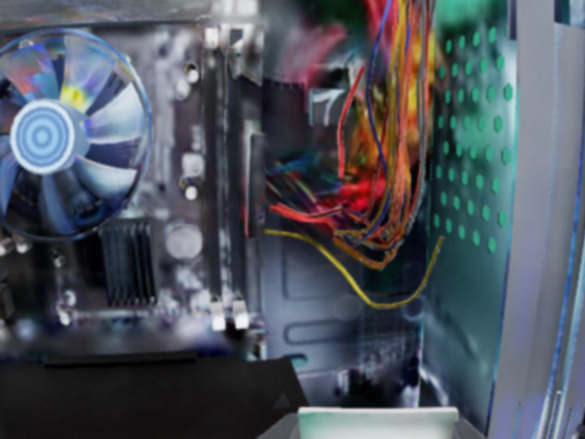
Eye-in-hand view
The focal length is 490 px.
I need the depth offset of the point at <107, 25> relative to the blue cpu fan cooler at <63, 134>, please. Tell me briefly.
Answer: 58 millimeters, approximately.
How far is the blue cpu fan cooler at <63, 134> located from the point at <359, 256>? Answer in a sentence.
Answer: It comes to 156 millimeters.
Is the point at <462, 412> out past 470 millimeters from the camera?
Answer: no
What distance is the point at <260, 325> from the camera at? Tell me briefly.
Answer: Maybe 281 millimeters.
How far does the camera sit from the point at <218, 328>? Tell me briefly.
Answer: Depth: 255 millimeters.
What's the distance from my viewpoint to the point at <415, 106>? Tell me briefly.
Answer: 285 millimeters, roughly.
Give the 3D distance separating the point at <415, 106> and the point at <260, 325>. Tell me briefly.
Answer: Somewhere around 159 millimeters.
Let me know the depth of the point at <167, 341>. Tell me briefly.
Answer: About 273 millimeters from the camera.
